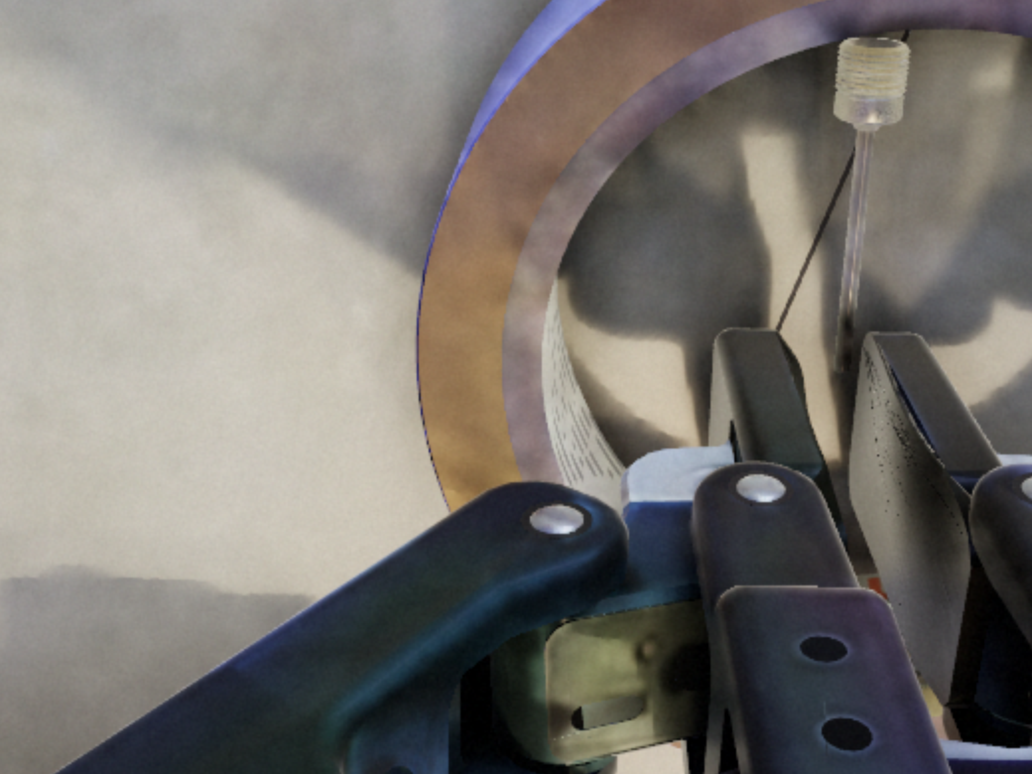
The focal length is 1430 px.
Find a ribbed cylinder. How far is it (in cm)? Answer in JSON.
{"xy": [866, 62], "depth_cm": 15.0}
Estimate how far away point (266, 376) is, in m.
0.171
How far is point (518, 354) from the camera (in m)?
0.144
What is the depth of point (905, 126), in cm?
16.0
